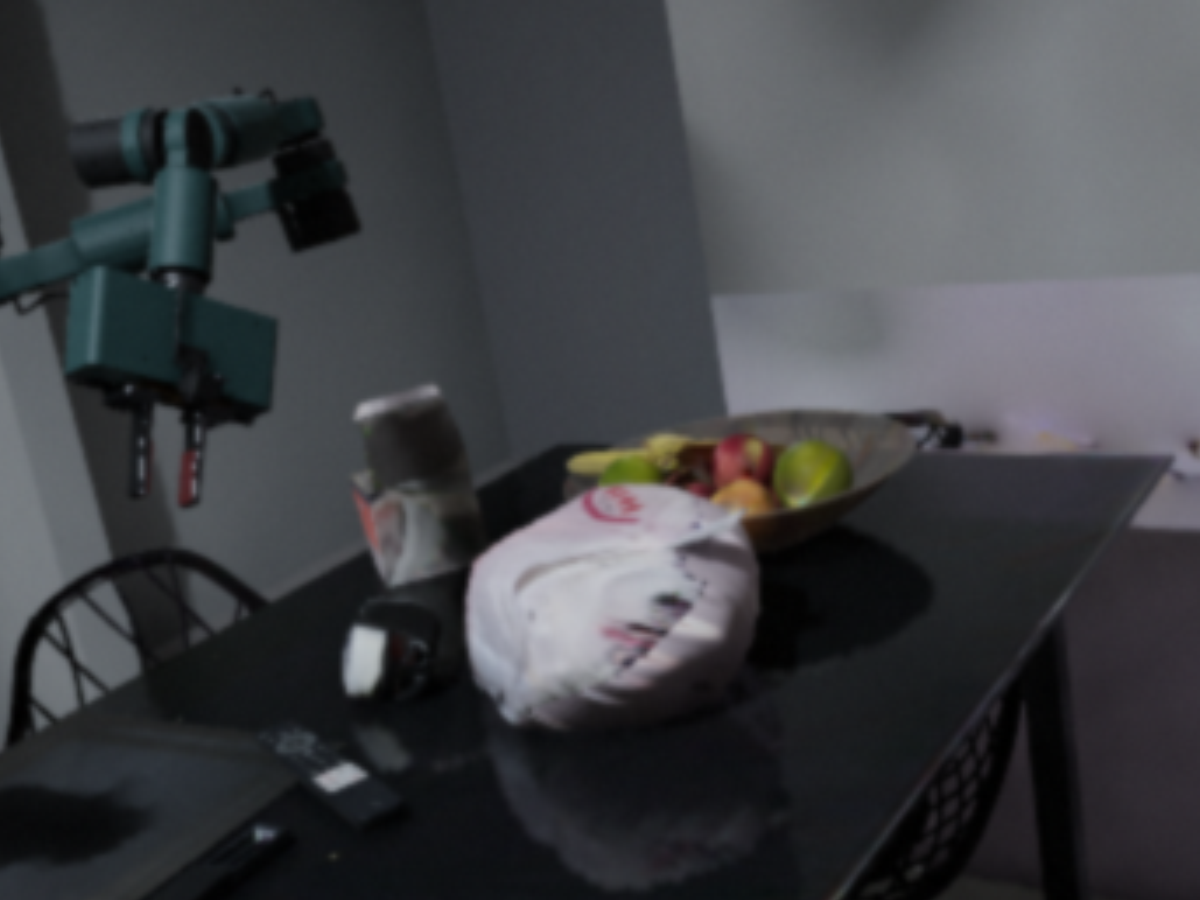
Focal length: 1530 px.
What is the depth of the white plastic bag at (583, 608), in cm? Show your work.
True span ≈ 23.6 cm
Endpoints: (465, 617), (758, 596)
Span in the image = √((758 − 465)² + (617 − 596)²) = 294 px
Depth = focal length × true span / span in the image = 1530 × 23.6 / 294 = 122.8 cm
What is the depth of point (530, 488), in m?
1.836
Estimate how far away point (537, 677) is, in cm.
114.2
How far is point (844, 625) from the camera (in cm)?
130.0
